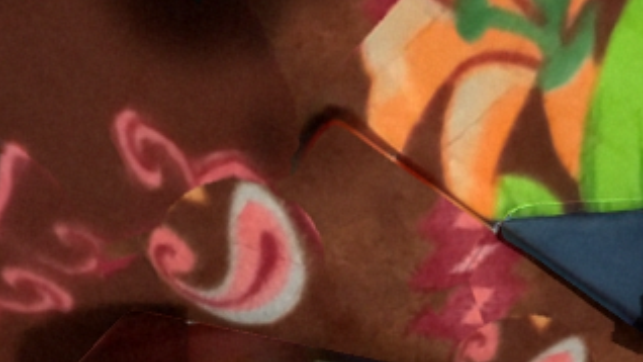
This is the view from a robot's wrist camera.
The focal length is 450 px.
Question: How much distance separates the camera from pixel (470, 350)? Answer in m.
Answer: 0.228 m

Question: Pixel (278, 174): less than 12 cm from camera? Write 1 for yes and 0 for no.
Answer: 0

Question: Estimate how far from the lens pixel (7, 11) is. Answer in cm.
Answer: 20.7 cm

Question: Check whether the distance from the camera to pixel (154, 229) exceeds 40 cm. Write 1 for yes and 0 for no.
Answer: 0

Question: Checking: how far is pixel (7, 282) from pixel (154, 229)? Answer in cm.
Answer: 8.1 cm

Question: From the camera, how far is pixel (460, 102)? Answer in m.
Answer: 0.203 m

